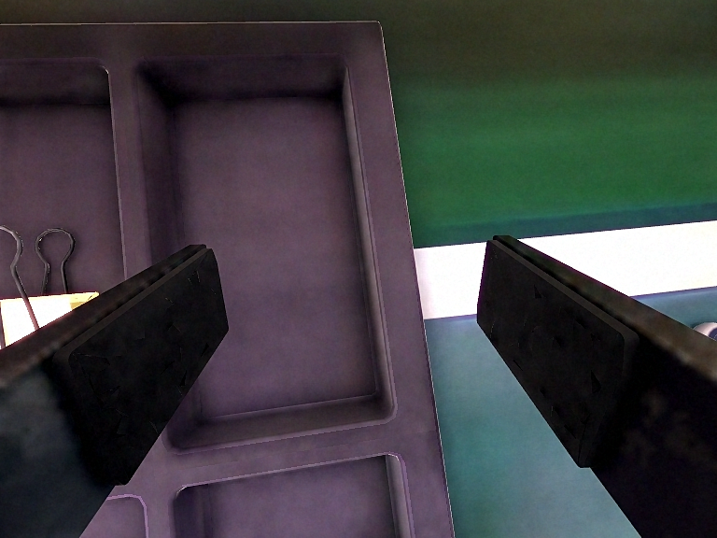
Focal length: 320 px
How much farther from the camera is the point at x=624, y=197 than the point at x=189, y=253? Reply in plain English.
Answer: Along the optical axis, the point at x=624, y=197 is offset behind the point at x=189, y=253 by 5.7 inches.
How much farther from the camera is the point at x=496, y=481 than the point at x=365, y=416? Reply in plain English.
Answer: Along the optical axis, the point at x=496, y=481 is offset behind the point at x=365, y=416 by 1.0 inches.
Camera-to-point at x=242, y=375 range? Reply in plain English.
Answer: The scene depth at the point at x=242, y=375 is 6.2 inches.
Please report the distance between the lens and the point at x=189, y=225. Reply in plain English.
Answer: From the lens, the point at x=189, y=225 is about 6.3 inches away.
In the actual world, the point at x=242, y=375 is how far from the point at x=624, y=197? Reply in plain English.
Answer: Going straight from the point at x=242, y=375 to the point at x=624, y=197 covers 10.5 inches.
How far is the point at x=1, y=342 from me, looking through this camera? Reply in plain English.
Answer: The distance between the lens and the point at x=1, y=342 is 5.2 inches.
